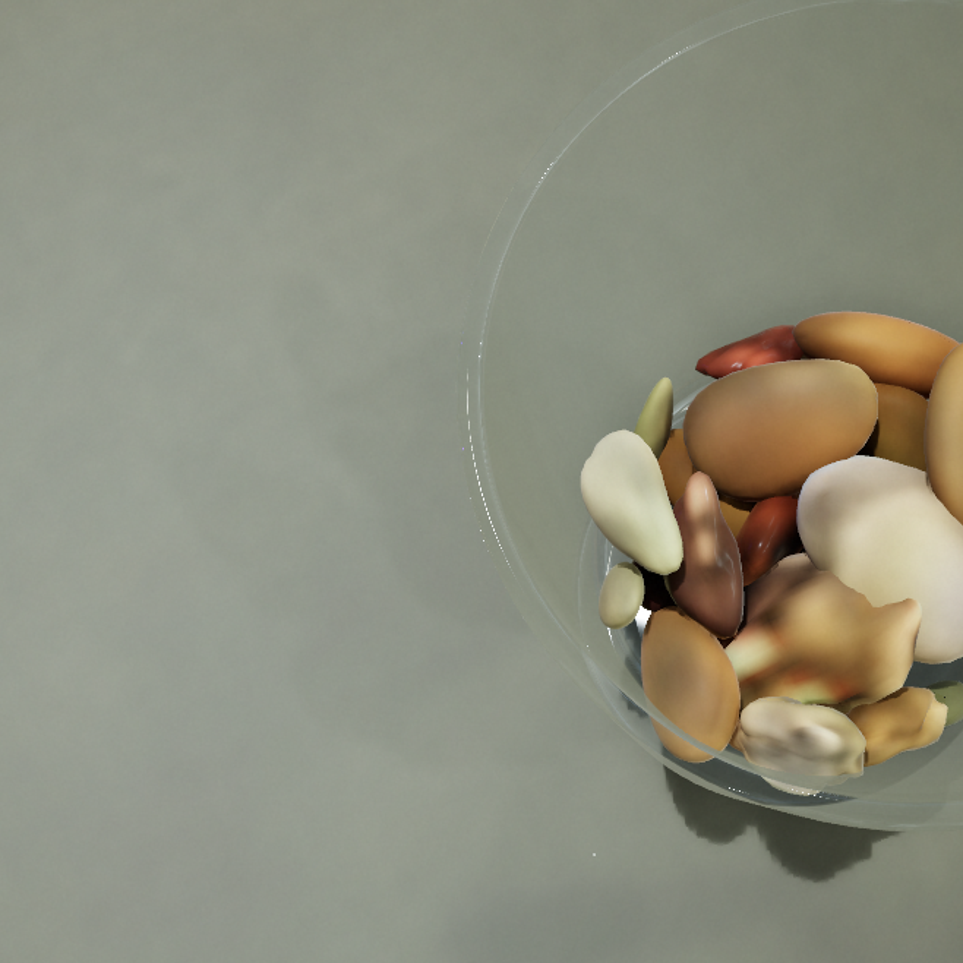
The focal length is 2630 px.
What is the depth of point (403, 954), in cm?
30.0
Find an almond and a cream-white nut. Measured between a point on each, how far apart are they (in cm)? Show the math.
Almond: at (733, 433), depth ≈ 27.9 cm
Cream-white nut: at (925, 562), depth ≈ 27.4 cm
Difference across the image ≈ 2.3 cm
Depth difference = 27.9 - 27.4 = 0.5 cm
Straight-line distance = √(difference across the image² + depth difference²) = √(2.3² + 0.5²) = 2.4 cm
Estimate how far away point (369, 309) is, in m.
0.32
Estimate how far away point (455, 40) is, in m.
0.33
